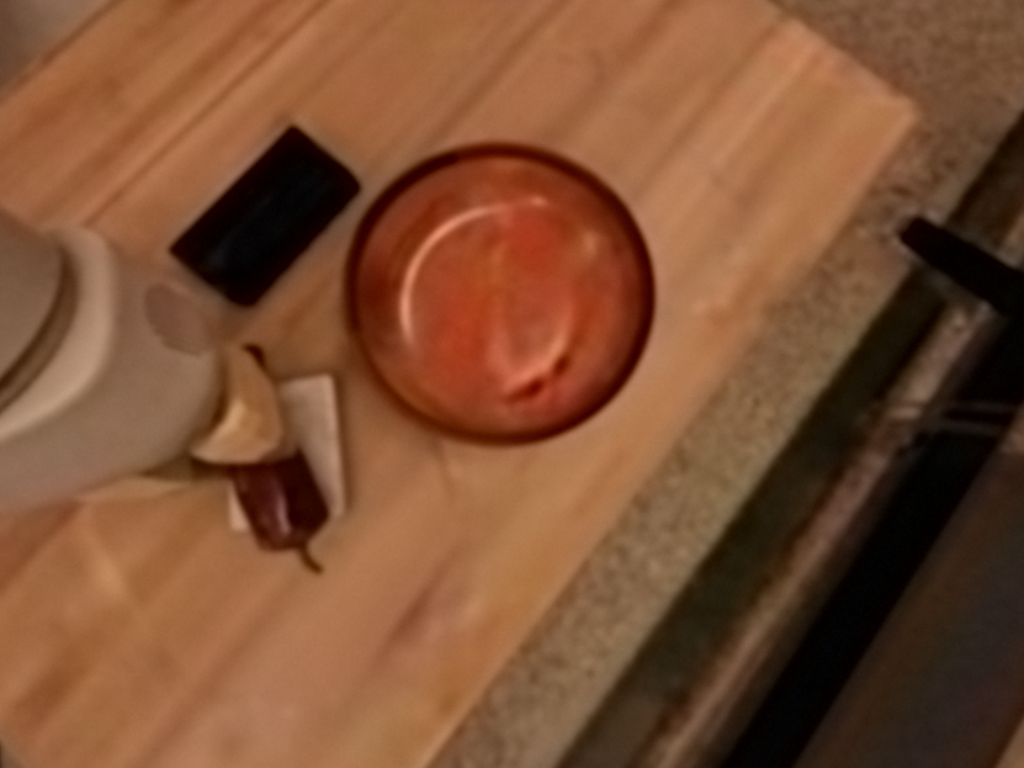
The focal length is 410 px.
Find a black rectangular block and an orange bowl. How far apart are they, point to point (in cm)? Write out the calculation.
Black rectangular block: pixel (316, 180), depth ≈ 30.2 cm
Orange bowl: pixel (484, 234), depth ≈ 31.6 cm
Offset across the image ≈ 13.0 cm
Depth offset = 31.6 - 30.2 = 1.4 cm
Total distance = √(offset across the image² + depth offset²) = √(13.0² + 1.4²) = 13.1 cm
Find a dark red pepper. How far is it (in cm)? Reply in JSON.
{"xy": [265, 504], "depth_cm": 23.0}
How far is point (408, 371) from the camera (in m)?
0.288
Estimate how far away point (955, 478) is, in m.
0.651
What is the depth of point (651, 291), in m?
0.270
